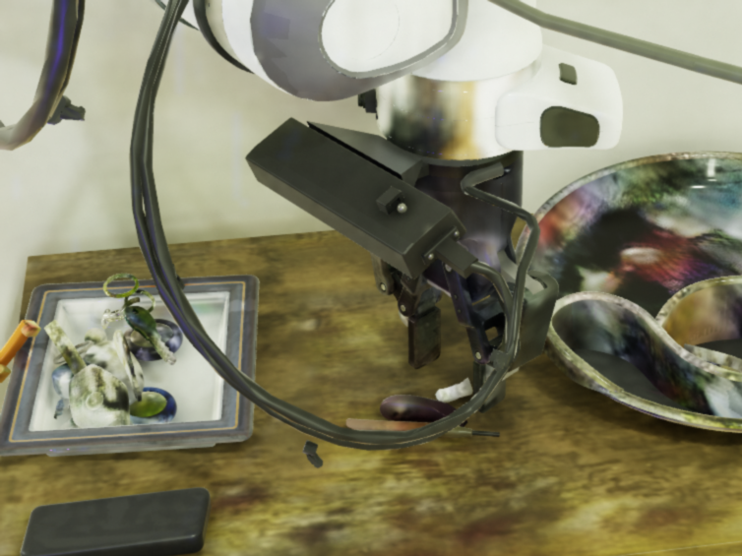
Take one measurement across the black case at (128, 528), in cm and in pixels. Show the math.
True span ≈ 9.6 cm
Edge pixels: (23, 540), (208, 519)
Span in the image = √((208 − 23)² + (540 − 519)²) = 186 px
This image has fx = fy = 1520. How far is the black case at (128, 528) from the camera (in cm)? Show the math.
Distance = focal length × true span / span in the image = 1520 × 9.6 / 186 = 78.5 cm
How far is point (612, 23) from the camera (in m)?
1.031
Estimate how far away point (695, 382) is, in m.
0.882
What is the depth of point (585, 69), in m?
0.820
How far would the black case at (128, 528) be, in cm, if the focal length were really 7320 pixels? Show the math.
Distance = focal length × true span / span in the image = 7320 × 9.6 / 186 = 377.8 cm
